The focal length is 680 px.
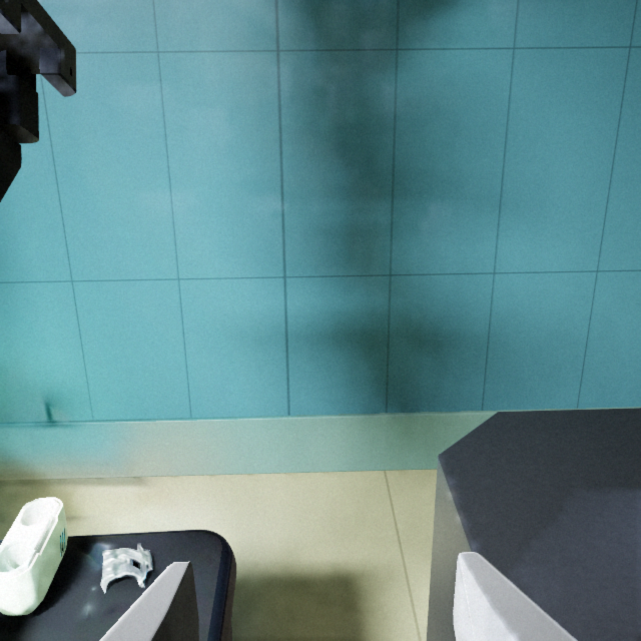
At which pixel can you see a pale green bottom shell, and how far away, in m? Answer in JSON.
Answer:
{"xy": [36, 583], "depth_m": 0.313}

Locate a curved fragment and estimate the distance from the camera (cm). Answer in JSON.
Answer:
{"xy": [116, 565], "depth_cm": 34.3}

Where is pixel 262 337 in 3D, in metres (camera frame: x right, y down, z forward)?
(-0.071, 0.020, 0.829)

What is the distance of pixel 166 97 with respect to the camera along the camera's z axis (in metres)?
0.724

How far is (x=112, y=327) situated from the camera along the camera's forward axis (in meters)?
0.818

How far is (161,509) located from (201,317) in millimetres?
240

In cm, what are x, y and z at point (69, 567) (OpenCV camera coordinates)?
(-13.1, 12.8, 35.2)

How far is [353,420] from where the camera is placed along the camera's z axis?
2.850 feet

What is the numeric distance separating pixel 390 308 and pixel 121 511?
1.345 feet

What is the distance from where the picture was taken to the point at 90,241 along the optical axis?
0.779 m

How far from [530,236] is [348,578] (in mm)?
437

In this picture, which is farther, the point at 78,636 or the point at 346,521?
the point at 346,521

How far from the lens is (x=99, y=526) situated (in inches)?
31.49

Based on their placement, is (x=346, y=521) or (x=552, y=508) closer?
(x=552, y=508)

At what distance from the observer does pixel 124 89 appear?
720 millimetres

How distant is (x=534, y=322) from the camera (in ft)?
2.733

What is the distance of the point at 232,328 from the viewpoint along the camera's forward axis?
82.3 cm

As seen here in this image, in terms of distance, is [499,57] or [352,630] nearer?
[352,630]

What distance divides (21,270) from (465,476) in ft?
1.882
